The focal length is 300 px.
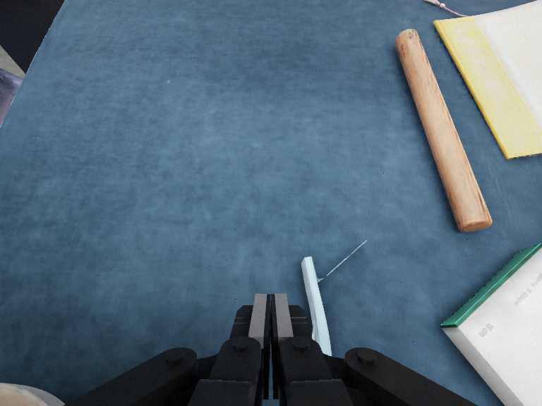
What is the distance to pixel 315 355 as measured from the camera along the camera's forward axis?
8.6 cm

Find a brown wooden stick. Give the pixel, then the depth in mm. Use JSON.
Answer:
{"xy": [451, 146], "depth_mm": 284}

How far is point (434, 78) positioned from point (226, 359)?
0.349m

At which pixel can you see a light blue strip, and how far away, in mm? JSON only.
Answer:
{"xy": [320, 337], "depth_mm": 218}

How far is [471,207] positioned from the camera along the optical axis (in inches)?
10.22

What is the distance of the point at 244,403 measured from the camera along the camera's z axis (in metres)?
0.062

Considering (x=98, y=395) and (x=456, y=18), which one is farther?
(x=456, y=18)

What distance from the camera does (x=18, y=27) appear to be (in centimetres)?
52.9

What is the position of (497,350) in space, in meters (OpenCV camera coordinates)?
(0.161, 0.105, 0.214)

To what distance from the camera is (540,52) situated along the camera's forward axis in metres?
0.359

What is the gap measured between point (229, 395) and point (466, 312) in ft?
0.739

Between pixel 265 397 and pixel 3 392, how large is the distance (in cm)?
19.1

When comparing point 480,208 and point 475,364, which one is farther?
point 480,208

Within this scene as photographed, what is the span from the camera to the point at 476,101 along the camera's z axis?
0.338 metres

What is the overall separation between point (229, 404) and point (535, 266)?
11.11 inches

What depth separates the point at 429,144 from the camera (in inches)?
12.08

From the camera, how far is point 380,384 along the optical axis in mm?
75

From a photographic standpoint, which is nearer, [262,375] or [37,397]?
[262,375]

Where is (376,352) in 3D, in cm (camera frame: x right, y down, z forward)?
(3.1, 4.4, 8.8)
